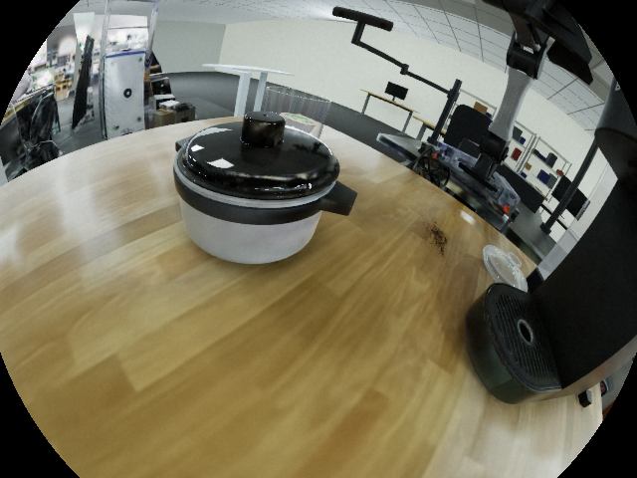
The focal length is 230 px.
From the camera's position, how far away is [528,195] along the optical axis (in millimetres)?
714

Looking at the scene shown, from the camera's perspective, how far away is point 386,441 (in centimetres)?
9.2

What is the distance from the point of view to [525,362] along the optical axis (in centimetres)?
11.3

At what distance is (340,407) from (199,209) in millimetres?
140

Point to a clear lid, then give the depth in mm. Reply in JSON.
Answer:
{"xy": [506, 262], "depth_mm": 246}

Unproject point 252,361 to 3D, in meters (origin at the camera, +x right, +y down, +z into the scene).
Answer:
(-0.037, 0.068, 0.113)

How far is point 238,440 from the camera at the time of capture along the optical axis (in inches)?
3.08

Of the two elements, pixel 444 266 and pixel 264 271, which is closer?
pixel 264 271

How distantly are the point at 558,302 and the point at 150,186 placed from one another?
0.442 metres

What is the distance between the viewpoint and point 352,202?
6.12 inches

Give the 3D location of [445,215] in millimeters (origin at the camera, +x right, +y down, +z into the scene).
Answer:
(201, -37, 330)

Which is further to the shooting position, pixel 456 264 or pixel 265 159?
pixel 456 264

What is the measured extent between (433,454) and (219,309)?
16.4 centimetres

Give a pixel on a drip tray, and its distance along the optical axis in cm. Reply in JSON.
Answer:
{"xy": [511, 358], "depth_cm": 11.4}

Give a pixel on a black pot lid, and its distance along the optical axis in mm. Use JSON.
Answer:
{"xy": [272, 166], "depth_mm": 133}

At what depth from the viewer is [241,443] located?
0.077 m

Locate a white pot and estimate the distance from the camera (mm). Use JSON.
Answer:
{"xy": [287, 222], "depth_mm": 139}

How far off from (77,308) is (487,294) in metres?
0.315

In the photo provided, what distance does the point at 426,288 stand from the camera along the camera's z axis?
19.5 cm

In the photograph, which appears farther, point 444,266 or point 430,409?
point 444,266

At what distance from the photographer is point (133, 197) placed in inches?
7.02
